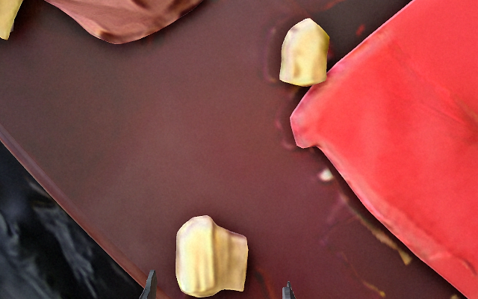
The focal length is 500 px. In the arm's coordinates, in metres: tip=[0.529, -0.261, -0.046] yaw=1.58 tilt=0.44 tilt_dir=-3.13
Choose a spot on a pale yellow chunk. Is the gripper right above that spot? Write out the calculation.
Pale yellow chunk: pixel (203, 243)
Spot straight below the gripper: (220, 263)
Error right in the picture: about -0.005 m
Error up in the picture: about 0.007 m
Picture right, in the arm's axes = (cos(yaw), sin(yaw)) = (cos(1.58), sin(1.58)) = (-0.009, 1.000)
Picture up, in the arm's axes = (-sin(yaw), cos(yaw)) = (-1.000, -0.009)
Move = error right * picture right + error up * picture up = -0.005 * (-0.009, 1.000) + 0.007 * (-1.000, -0.009) = (-0.007, -0.005) m
Target = tip + move = (0.529, -0.261) + (-0.007, -0.005) = (0.522, -0.266) m
Length of the move = sqrt((-0.007)^2 + (-0.005)^2) = 0.009 m
Lined up (within 0.02 m)? 0.009 < 0.02, so yes
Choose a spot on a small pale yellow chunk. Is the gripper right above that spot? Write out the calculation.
Small pale yellow chunk: pixel (298, 43)
Spot straight below the gripper: (220, 263)
Error right in the picture: about 0.026 m
Error up in the picture: about 0.071 m
Picture right, in the arm's axes = (cos(yaw), sin(yaw)) = (cos(1.58), sin(1.58)) = (-0.009, 1.000)
Picture up, in the arm's axes = (-sin(yaw), cos(yaw)) = (-1.000, -0.009)
Move = error right * picture right + error up * picture up = 0.026 * (-0.009, 1.000) + 0.071 * (-1.000, -0.009) = (-0.071, 0.025) m
Target = tip + move = (0.529, -0.261) + (-0.071, 0.025) = (0.458, -0.236) m
Length of the move = sqrt((-0.071)^2 + 0.025^2) = 0.075 m
Lined up (within 0.02 m)? 0.075 >= 0.02, so no
